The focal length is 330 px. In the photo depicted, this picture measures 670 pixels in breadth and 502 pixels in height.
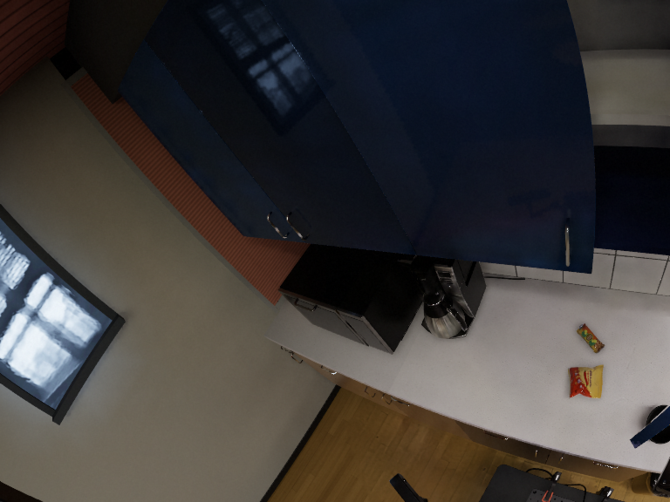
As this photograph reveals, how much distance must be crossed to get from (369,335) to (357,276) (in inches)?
9.18

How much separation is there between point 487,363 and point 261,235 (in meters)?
1.002

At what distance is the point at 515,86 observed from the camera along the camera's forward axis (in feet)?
1.213

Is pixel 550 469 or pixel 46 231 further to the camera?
pixel 550 469

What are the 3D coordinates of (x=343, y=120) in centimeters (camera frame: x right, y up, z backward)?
(1.6, 24.7, -59.9)

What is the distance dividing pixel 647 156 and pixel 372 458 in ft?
6.830

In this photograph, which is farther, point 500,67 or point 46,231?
point 46,231

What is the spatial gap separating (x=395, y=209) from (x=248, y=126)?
16.34 inches

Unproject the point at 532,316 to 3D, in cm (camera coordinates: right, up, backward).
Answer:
(74.8, -24.9, -109.4)

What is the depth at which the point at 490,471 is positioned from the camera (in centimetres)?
141.8

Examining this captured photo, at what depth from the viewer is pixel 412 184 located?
64.3cm

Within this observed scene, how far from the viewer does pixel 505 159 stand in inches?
18.69

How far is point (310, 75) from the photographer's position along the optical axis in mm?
548

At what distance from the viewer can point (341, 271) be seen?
1332 mm

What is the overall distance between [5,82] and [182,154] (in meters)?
0.861

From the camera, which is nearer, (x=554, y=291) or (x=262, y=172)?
(x=262, y=172)

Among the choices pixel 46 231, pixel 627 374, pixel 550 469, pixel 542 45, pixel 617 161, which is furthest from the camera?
pixel 550 469

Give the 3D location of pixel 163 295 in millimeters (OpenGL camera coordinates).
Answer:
(-794, -204, -1397)

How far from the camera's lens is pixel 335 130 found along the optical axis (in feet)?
2.083

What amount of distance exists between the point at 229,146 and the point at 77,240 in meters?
0.830

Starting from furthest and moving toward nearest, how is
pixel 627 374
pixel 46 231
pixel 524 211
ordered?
pixel 46 231 → pixel 627 374 → pixel 524 211

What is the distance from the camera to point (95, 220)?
45.05 inches

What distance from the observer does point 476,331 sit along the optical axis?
3.906 feet
